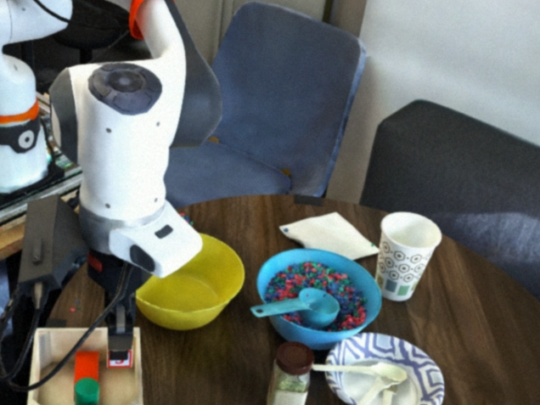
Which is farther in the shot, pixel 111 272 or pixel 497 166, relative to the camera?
pixel 497 166

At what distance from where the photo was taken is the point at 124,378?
38.53 inches

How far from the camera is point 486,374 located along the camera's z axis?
1083 millimetres

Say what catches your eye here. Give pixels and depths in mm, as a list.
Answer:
- blue bowl (322, 343): 1042 mm
- paper cup (398, 267): 1139 mm

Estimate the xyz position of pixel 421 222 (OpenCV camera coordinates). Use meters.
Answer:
(0.228, 0.030, 1.176)

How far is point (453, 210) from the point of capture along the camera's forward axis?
7.437ft

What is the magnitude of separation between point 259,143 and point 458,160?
0.832 m

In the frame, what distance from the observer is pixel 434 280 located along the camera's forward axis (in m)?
1.236

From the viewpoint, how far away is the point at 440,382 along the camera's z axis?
3.289 feet

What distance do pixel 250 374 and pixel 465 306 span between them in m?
0.373

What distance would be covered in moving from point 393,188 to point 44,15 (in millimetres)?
1389

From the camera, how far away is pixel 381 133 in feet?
7.780

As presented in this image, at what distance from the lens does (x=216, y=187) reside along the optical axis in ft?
8.314

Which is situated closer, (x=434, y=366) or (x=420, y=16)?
(x=434, y=366)

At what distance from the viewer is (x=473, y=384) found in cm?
106.3

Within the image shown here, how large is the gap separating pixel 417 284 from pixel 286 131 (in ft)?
5.310

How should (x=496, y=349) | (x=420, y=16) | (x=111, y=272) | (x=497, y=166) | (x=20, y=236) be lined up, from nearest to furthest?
(x=111, y=272)
(x=496, y=349)
(x=20, y=236)
(x=497, y=166)
(x=420, y=16)

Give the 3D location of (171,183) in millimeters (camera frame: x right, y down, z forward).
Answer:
(-325, -61, 2516)
